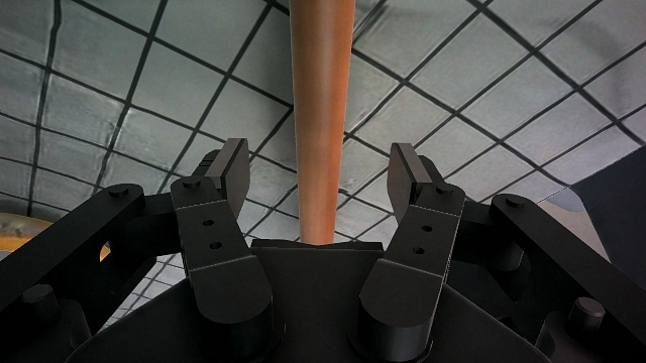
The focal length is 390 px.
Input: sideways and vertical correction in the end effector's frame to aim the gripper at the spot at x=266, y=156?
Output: Left: 3.4 cm, then down: 3.4 cm
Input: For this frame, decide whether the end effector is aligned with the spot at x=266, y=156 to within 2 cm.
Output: No
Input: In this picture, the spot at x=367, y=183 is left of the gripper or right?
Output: right
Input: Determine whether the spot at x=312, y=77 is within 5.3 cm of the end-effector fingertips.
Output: Yes
